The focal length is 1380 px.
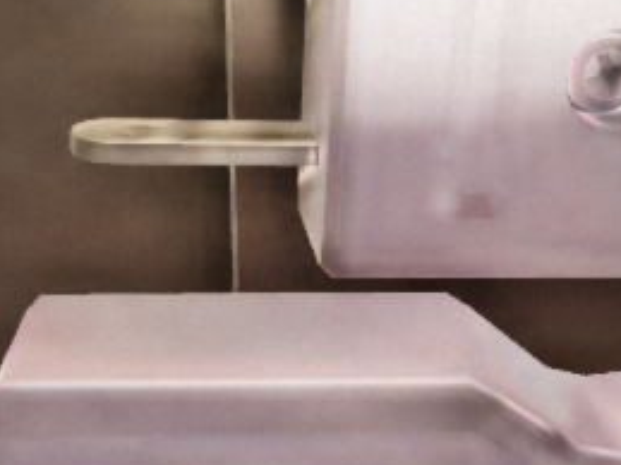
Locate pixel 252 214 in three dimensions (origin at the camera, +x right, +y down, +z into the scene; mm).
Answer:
(-4, -1, 101)

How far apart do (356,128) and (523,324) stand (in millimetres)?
30

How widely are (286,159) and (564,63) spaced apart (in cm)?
1.9

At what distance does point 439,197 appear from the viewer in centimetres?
8.6

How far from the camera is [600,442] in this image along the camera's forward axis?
0.078 metres

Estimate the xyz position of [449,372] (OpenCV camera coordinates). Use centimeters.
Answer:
(0.8, 0.8, 7.5)

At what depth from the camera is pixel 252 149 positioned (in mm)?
88

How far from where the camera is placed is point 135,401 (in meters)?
0.074

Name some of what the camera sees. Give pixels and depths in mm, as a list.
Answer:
- pink plug [408,432]: 74 mm

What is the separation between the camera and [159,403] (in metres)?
0.074

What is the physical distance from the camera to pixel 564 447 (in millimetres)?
76

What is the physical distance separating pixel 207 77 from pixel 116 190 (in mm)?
11

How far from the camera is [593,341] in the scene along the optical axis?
0.108 meters

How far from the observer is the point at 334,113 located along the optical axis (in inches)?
3.30
